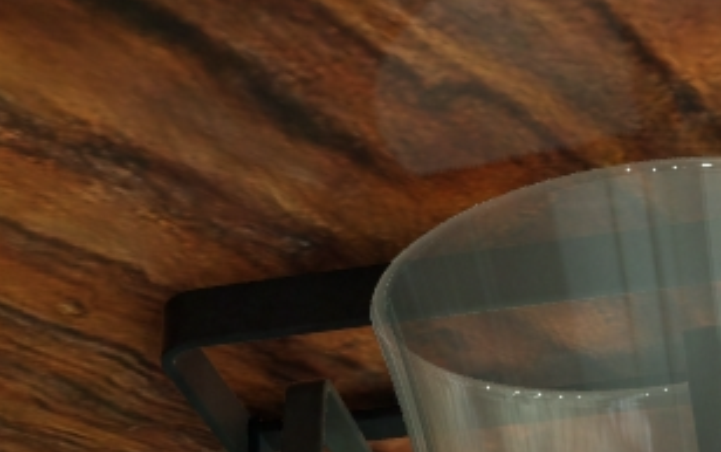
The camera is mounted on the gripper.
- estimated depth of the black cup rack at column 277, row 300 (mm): 287
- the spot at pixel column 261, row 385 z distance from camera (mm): 337
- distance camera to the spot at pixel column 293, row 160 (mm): 261
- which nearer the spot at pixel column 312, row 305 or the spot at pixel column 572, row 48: spot at pixel column 572, row 48
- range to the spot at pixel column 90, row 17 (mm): 225
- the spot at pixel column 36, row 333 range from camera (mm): 311
